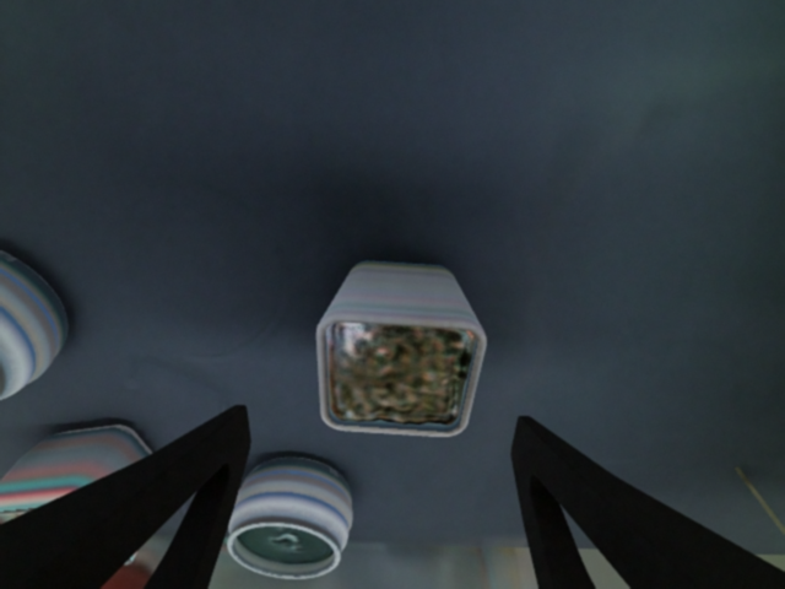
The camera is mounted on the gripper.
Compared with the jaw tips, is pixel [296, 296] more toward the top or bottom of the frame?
top
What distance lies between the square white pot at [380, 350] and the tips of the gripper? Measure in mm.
23 mm
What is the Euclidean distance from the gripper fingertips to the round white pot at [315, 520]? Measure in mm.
116 mm
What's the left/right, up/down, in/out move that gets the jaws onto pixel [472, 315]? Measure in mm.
26 mm to the right, then 24 mm up, then 20 mm forward
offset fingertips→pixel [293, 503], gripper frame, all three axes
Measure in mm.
45 mm to the left, then 92 mm down, then 49 mm forward
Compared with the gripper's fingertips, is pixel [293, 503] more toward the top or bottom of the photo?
bottom
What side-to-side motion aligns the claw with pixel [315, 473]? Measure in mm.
37 mm to the left
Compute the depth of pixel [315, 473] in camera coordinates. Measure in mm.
211 mm
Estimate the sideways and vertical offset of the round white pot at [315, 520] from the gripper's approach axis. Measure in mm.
34 mm to the left, then 100 mm down
